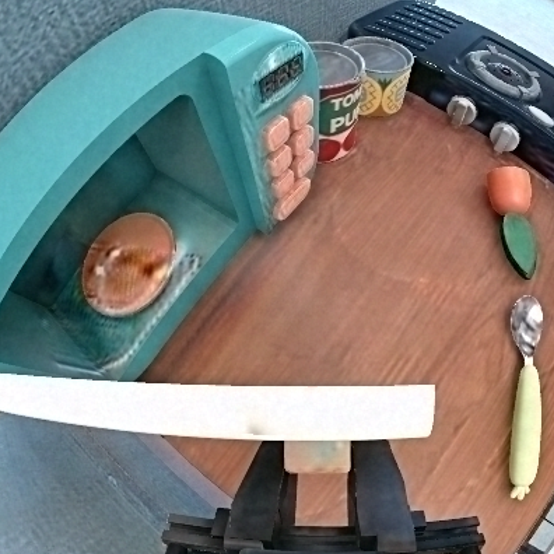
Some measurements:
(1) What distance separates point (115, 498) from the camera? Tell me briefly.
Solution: Somewhere near 25.5 cm.
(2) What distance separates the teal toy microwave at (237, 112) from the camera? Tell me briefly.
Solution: Somewhere near 14.5 cm.
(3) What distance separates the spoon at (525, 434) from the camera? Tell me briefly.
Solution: Somewhere near 16.6 cm.
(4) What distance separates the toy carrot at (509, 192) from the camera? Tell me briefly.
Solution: Somewhere near 21.8 cm.
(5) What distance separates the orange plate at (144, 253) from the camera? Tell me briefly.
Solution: Somewhere near 23.2 cm.
